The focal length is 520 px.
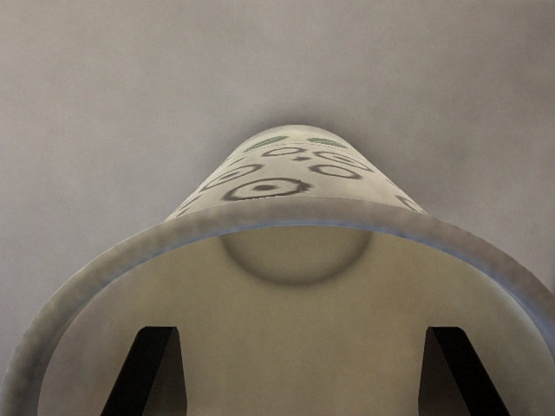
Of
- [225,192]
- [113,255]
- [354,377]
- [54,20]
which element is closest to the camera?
[113,255]

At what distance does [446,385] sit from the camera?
8.4 centimetres

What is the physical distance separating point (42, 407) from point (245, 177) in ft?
0.161

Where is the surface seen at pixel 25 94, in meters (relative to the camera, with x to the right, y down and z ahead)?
(-0.082, -0.037, 0.172)

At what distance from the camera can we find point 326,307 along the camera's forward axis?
0.172m

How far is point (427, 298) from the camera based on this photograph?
0.433 ft

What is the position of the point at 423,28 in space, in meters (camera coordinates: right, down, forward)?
(0.046, -0.056, 0.162)

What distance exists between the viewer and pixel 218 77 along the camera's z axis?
6.63 inches

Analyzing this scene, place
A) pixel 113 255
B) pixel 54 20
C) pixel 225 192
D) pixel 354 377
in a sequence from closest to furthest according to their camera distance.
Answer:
1. pixel 113 255
2. pixel 225 192
3. pixel 354 377
4. pixel 54 20

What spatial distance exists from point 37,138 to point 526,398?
161 mm

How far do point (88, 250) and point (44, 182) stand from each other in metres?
0.028

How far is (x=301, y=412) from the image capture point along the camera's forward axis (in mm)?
138

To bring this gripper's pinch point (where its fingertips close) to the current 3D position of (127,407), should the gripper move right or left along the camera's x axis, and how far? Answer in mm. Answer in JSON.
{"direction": "left", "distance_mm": 26}

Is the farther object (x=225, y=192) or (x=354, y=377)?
(x=354, y=377)

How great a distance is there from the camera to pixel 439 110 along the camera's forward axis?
0.171m

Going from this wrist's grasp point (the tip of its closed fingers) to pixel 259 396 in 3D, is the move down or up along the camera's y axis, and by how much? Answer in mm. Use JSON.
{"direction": "down", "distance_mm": 21}

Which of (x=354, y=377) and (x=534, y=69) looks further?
(x=534, y=69)

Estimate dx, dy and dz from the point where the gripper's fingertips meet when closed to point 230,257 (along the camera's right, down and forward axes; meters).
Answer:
(-0.020, -0.012, 0.078)

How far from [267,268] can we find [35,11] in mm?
110

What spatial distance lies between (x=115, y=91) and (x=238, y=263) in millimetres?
70

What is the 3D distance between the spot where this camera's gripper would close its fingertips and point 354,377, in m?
0.047

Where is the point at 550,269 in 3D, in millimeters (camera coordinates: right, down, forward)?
(101, 23, 192)

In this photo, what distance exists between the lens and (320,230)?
0.178 metres

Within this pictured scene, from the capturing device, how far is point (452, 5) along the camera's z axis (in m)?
0.160

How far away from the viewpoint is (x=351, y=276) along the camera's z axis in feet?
0.580
